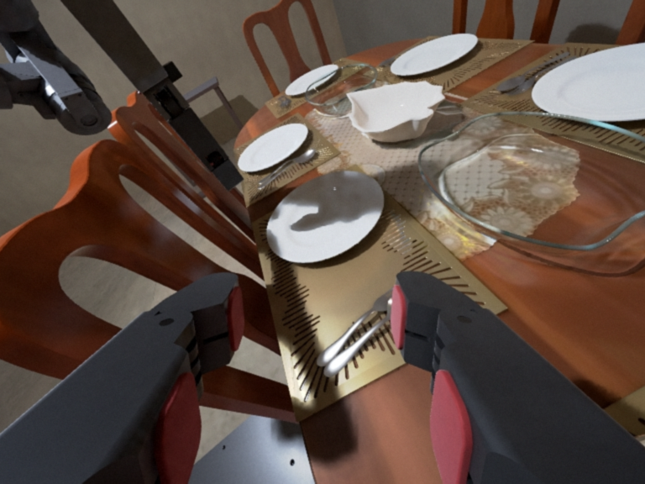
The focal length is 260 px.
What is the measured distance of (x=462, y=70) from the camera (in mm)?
738

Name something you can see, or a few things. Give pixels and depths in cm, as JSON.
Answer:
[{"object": "white ceramic serving dish", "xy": [406, 115], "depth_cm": 68.3}, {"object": "white plate", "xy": [440, 55], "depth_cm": 84.6}, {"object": "clear glass dish", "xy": [538, 171], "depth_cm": 41.9}]

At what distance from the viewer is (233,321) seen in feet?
0.473

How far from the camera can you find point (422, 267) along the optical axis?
39.4cm

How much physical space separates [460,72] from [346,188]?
526mm

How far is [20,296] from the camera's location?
181 mm

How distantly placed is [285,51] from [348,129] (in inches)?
33.73

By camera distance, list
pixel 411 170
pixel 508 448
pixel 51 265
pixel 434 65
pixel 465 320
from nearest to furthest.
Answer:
pixel 508 448 < pixel 465 320 < pixel 51 265 < pixel 411 170 < pixel 434 65

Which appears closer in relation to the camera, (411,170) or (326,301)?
(326,301)

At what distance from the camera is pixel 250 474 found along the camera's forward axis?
0.642 m

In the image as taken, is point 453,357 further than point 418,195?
No

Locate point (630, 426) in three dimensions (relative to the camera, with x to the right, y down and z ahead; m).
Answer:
(0.270, 0.161, 0.225)

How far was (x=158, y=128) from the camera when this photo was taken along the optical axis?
71.7 centimetres

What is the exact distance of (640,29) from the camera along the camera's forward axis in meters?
0.571

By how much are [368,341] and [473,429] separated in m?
0.297

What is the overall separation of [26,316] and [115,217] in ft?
0.523

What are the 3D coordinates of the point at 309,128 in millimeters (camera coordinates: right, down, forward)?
(-42, -397, 884)

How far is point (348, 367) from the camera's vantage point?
343mm
